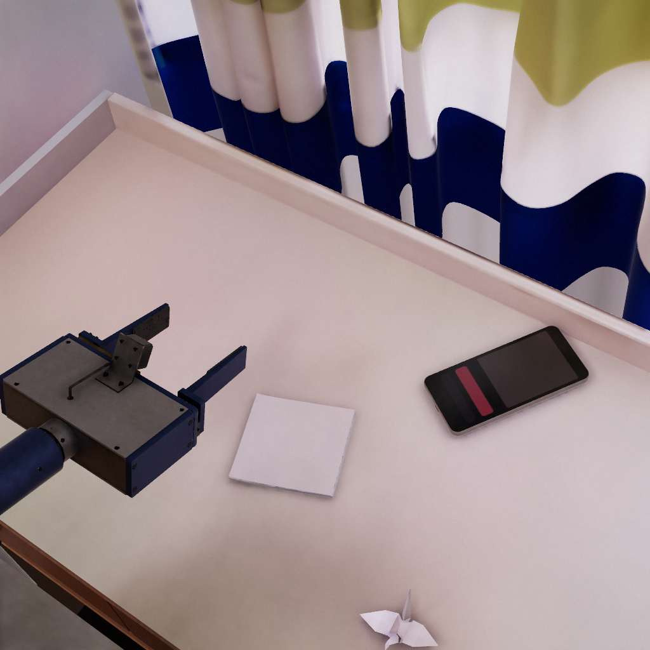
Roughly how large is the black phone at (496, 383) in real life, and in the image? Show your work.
Physical size ≈ 15.5 cm
Edge pixels: (436, 409), (574, 350)
Size in the image = sqrt((574 - 436)^2 + (409 - 350)^2) = 150 px
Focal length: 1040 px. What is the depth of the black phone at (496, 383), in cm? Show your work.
Depth = focal length * physical size / size in the image = 1040 * 15.5 / 150 = 107.5 cm
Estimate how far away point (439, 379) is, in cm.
106.0
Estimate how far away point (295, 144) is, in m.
1.321
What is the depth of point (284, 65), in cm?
121.4
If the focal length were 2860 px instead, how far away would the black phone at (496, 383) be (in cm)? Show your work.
Depth = focal length * physical size / size in the image = 2860 * 15.5 / 150 = 295.5 cm
